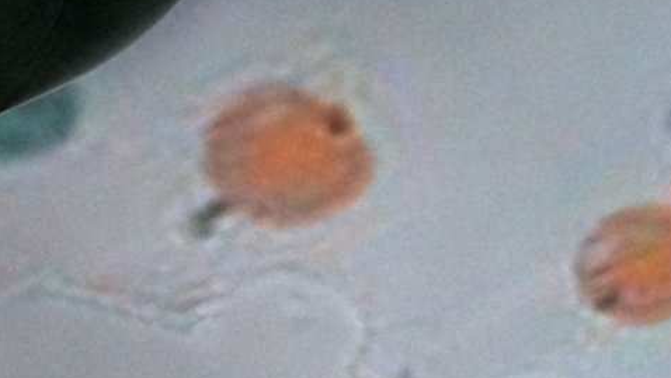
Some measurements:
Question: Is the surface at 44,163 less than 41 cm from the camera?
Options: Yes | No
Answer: Yes

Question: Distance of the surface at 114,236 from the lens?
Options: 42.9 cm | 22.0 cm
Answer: 22.0 cm

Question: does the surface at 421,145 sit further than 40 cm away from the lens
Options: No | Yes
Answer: No

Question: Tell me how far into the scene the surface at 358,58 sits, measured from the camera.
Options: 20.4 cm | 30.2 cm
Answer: 20.4 cm

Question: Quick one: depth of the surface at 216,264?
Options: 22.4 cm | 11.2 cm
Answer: 22.4 cm

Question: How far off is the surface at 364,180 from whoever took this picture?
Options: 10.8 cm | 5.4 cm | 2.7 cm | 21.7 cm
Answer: 21.7 cm

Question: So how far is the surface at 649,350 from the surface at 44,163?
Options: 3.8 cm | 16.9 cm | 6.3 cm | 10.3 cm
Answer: 10.3 cm

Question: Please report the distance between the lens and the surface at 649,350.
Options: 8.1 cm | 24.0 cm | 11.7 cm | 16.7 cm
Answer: 24.0 cm

